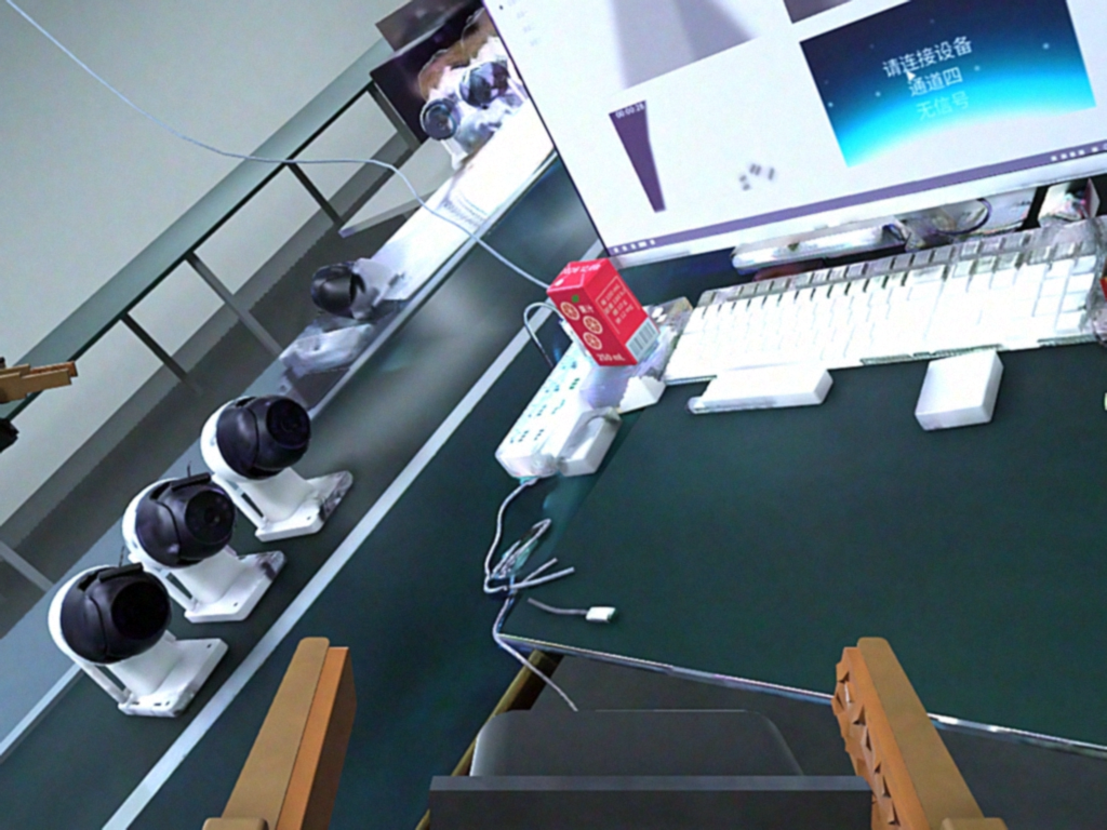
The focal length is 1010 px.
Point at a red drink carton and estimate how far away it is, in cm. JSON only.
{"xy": [624, 342], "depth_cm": 106.5}
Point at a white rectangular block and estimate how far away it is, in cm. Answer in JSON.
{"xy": [816, 385], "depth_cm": 89.6}
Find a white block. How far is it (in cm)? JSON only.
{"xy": [958, 383], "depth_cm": 78.2}
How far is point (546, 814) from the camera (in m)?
0.06
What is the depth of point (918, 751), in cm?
13.1
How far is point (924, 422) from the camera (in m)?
0.79
